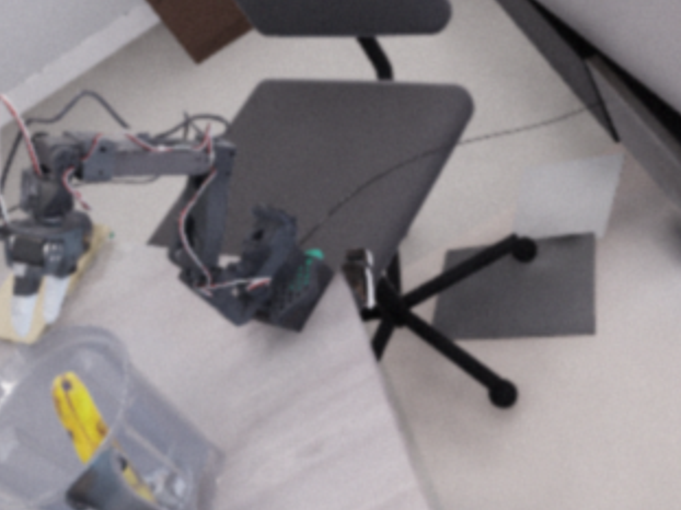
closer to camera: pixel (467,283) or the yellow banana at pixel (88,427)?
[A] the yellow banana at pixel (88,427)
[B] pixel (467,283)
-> [A]
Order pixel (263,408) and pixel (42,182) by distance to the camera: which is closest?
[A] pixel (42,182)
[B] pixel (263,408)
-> [A]
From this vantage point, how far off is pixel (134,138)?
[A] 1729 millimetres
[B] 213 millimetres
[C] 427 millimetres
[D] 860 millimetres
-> [D]
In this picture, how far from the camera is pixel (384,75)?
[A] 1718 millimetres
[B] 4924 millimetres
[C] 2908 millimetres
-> [A]
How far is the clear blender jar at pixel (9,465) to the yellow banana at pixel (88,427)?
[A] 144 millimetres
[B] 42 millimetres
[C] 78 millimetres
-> [C]
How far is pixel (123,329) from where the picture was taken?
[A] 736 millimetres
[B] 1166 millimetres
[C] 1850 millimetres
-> [B]
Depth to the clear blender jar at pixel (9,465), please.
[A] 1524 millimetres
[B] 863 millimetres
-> [B]
